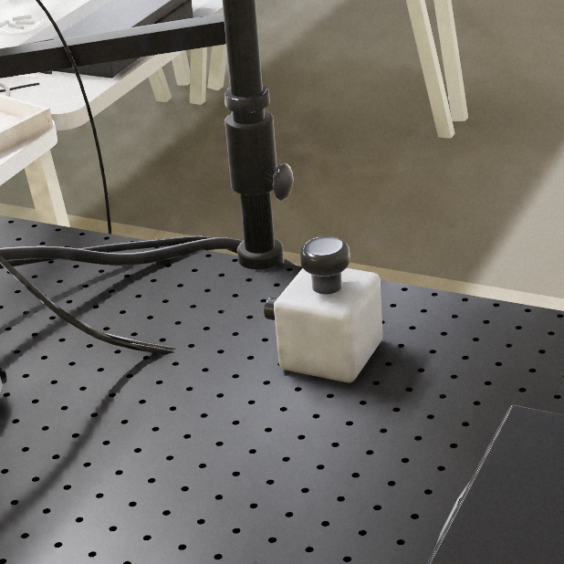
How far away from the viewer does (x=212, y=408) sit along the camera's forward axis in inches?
46.21

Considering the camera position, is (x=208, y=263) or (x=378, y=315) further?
(x=208, y=263)

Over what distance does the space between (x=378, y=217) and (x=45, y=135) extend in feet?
4.475

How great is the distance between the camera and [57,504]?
3.549 feet

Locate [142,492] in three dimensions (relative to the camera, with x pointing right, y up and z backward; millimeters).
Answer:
(-109, -164, -1086)

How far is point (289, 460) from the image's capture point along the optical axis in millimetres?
1106

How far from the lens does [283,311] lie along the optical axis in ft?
3.850

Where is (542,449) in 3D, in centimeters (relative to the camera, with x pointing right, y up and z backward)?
(18.3, -11.7, -97.3)

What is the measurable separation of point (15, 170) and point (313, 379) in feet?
2.381

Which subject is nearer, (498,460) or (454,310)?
(498,460)

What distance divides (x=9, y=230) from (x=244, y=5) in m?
0.397

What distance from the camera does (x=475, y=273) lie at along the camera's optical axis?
2849 millimetres

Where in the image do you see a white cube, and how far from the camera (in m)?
[341, 318], 1.151 m

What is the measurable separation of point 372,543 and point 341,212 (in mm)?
2131

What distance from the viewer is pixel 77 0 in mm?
2280

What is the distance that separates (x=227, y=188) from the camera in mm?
3257

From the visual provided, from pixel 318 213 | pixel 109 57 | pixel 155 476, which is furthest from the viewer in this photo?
pixel 318 213

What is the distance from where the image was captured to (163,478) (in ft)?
3.604
